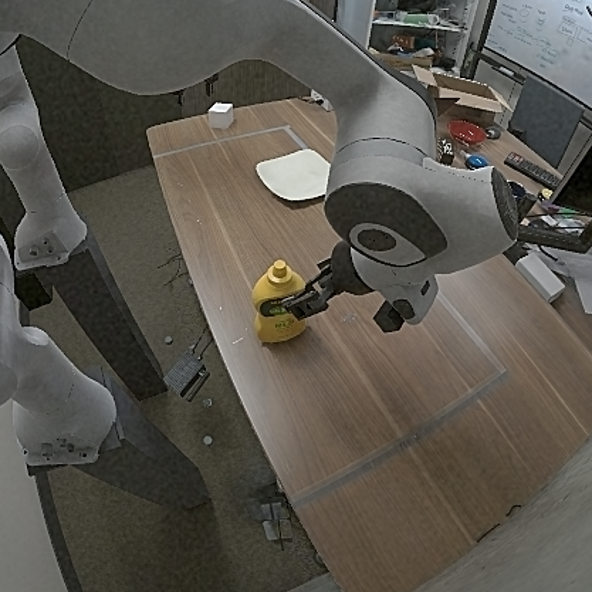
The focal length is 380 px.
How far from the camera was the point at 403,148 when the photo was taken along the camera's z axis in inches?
10.91

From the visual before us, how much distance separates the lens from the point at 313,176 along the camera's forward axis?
1048 mm

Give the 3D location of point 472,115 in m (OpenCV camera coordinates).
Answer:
(0.787, -0.808, 1.463)

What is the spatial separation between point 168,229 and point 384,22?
1882 mm

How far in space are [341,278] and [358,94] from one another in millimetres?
214

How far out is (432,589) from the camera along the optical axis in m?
0.41

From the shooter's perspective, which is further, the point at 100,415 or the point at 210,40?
the point at 100,415

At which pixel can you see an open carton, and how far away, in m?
(480, 100), 1.368 m

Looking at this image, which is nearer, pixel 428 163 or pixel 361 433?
pixel 428 163

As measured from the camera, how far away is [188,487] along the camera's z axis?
1023 millimetres

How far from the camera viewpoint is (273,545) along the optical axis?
120.2 centimetres

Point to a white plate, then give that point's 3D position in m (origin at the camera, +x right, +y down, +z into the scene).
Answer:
[294,168], at (-0.008, -0.370, 1.070)

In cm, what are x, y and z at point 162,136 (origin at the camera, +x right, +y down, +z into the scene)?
(-46.8, -53.2, 118.4)

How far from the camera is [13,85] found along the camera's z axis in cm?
53.7

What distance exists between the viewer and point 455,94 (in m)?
1.38

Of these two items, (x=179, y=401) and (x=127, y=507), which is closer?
(x=127, y=507)

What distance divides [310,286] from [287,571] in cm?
120.0

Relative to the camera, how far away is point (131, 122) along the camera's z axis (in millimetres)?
2195

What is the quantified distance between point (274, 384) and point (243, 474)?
88.3 centimetres
